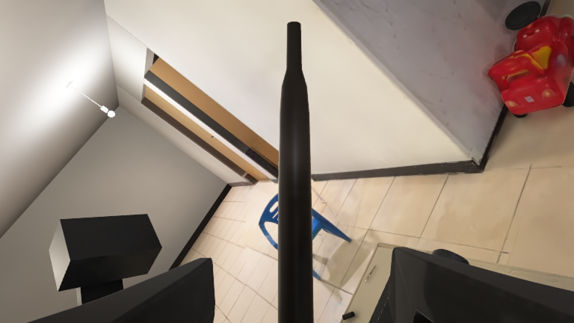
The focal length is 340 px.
Prompt: For this image, determine the depth of the red ride-on car at <550, 57>. (Unit: m) Number only.
Response: 1.57

Prompt: From where this photo was taken, how far away is the spot at <438, 113> (m)? Number only.
Response: 1.74

Prompt: The spot at <386, 61> is how far from the camera (m)? Number only.
Response: 1.62

